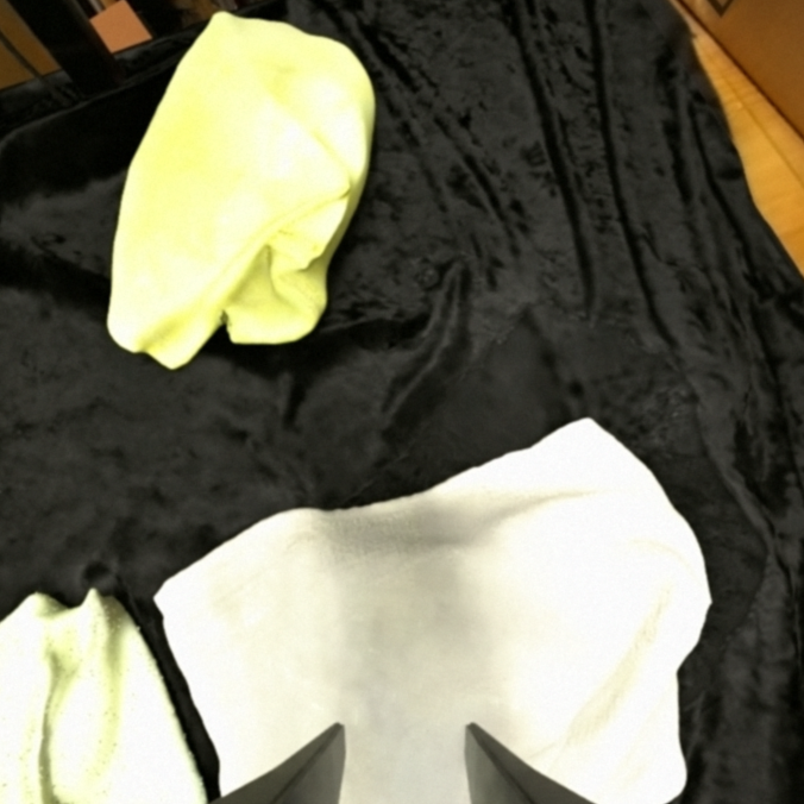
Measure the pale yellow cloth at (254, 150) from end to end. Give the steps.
Physical size ≈ 20.4 cm
Edges: (188, 361), (294, 27)
Size in the image = √((294 - 188)² + (361 - 27)²) = 350 px
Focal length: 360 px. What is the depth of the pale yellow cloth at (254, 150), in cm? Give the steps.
Depth = focal length · physical size / size in the image = 360 · 20.4 / 350 = 21.0 cm
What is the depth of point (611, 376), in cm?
21.3
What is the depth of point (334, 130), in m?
0.198
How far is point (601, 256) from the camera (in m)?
0.219
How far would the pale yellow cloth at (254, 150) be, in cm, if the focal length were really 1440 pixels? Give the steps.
Depth = focal length · physical size / size in the image = 1440 · 20.4 / 350 = 83.9 cm
